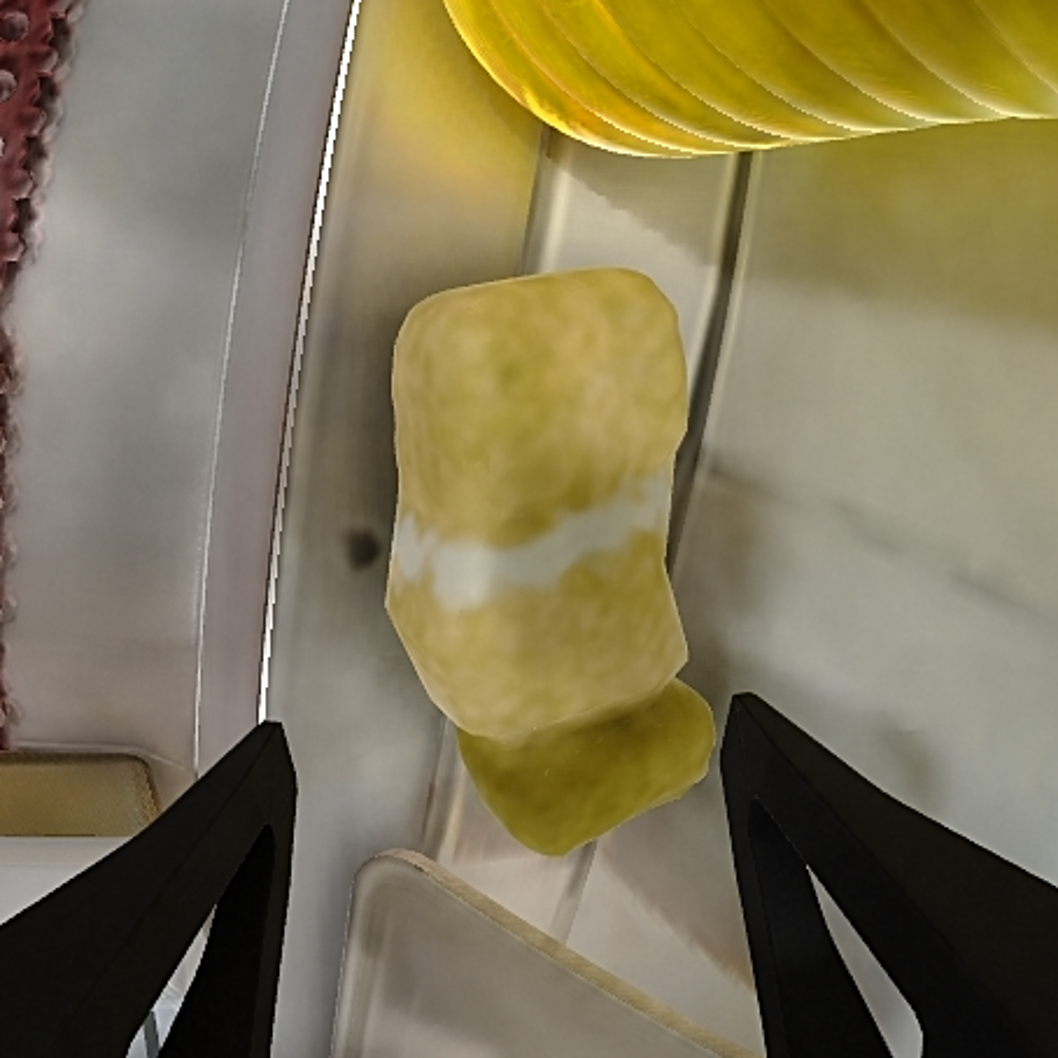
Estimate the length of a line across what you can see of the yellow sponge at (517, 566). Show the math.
True size: about 4.9 cm
Edges: (389, 576), (666, 555)
Apparent size = sqrt((666 - 389)^2 + (576 - 555)^2) = 278 px
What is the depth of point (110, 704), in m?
0.323
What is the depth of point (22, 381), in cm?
27.7
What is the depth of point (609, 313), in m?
0.128
